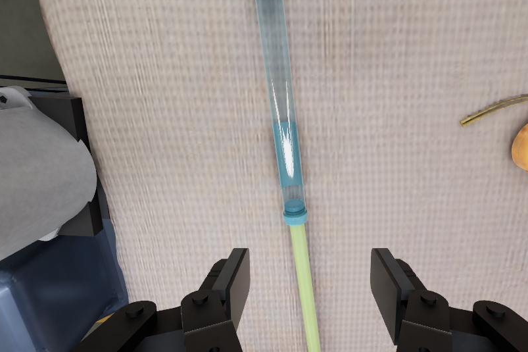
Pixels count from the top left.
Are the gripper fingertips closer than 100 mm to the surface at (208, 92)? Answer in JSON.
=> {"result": false}
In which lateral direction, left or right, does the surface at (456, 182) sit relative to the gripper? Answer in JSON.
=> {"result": "right"}
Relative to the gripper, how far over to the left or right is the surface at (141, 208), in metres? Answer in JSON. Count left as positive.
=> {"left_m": 0.208}
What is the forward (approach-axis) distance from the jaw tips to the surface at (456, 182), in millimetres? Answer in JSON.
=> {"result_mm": 236}
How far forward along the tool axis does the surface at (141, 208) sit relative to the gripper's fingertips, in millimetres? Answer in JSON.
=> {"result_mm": 237}
